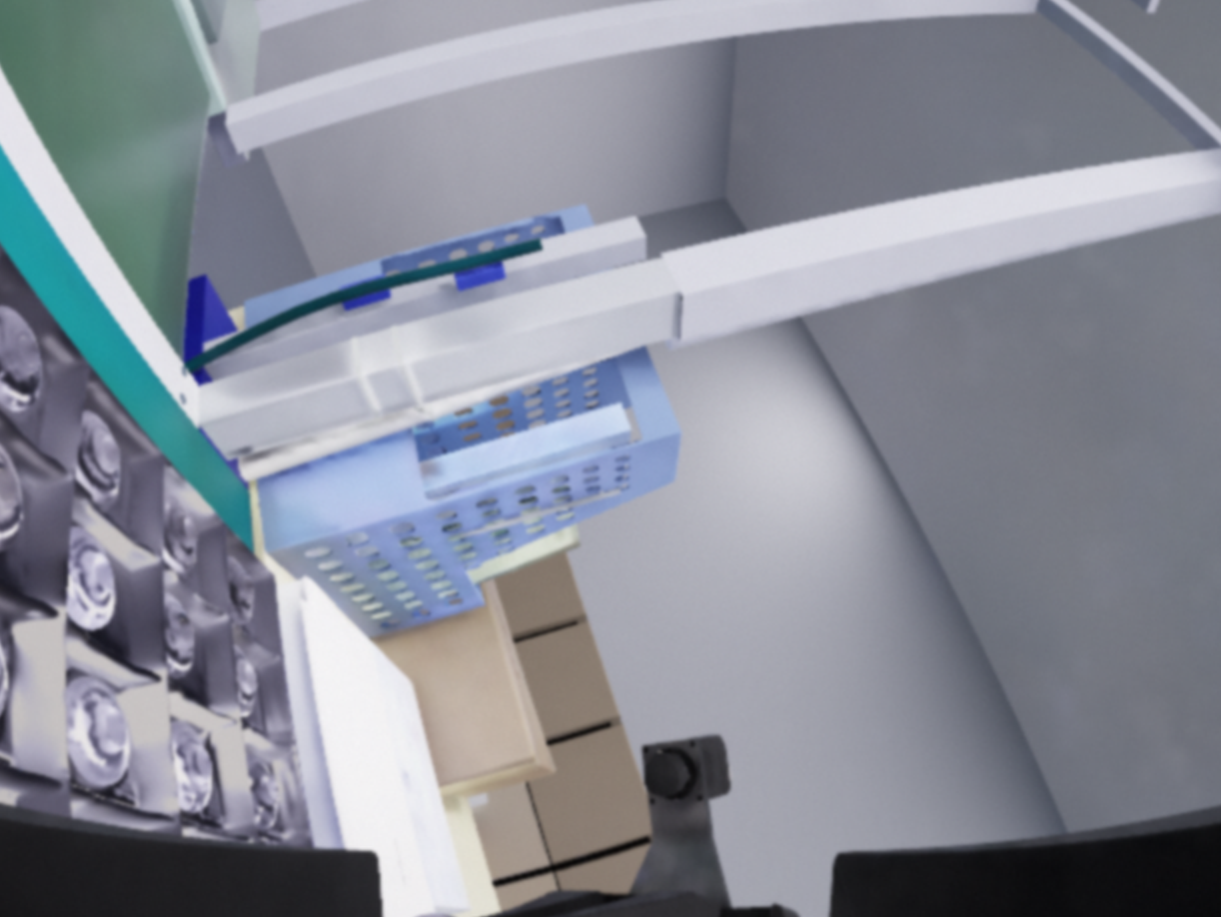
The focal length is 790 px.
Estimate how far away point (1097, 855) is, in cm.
3.6
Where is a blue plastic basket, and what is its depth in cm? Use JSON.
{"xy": [329, 509], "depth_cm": 54.2}
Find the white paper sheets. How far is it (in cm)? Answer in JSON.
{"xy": [333, 651], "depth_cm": 49.4}
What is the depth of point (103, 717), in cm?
21.4
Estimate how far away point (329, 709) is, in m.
0.443
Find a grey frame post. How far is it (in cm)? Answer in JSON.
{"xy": [259, 421], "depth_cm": 49.2}
